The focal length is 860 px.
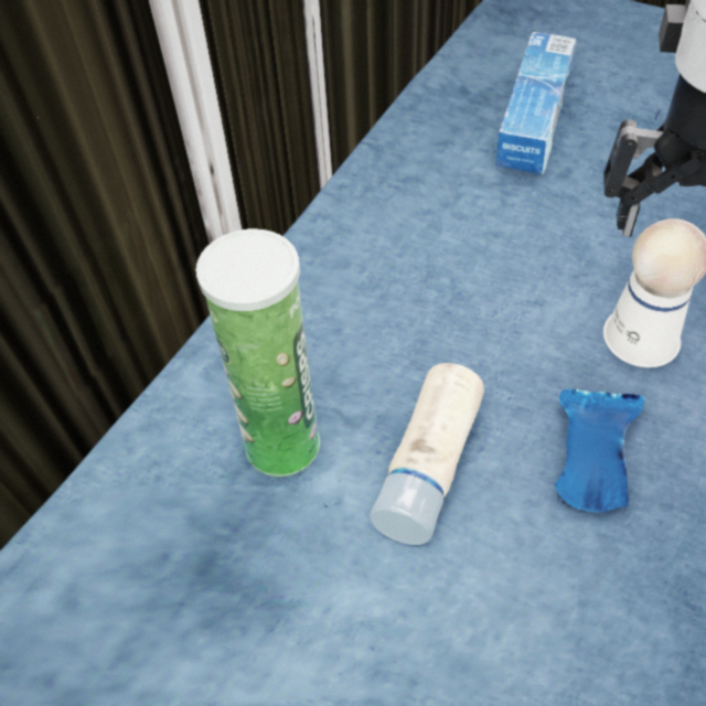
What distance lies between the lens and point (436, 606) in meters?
0.68

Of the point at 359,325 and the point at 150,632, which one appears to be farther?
the point at 359,325

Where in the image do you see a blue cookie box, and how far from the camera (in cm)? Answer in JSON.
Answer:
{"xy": [545, 53], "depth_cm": 105.4}

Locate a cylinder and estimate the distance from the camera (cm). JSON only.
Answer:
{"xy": [430, 444], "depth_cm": 71.2}

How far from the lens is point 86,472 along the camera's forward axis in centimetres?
76.8

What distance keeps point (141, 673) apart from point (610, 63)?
92.6 cm

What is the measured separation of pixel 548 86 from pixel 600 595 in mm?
606

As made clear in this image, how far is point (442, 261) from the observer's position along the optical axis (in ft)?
2.99

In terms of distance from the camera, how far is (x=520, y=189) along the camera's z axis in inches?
38.54

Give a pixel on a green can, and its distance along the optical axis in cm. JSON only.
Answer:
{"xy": [278, 346], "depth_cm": 61.9}

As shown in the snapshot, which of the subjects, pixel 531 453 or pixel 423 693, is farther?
pixel 531 453

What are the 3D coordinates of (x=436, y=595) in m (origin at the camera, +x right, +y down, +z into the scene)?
(0.067, 0.193, 0.685)

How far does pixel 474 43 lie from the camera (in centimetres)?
116.3

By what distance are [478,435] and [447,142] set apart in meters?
0.42

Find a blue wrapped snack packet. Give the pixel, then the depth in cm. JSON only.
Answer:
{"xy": [590, 474], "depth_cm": 73.1}

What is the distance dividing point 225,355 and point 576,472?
12.49 inches

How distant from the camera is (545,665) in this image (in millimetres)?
648

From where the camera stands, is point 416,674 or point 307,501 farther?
point 307,501

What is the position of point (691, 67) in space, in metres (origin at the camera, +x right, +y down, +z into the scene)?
(0.231, -0.195, 0.587)

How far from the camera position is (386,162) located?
1.02 metres

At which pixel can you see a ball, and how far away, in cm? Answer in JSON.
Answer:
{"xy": [674, 259], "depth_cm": 72.1}

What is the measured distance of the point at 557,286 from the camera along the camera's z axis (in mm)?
885
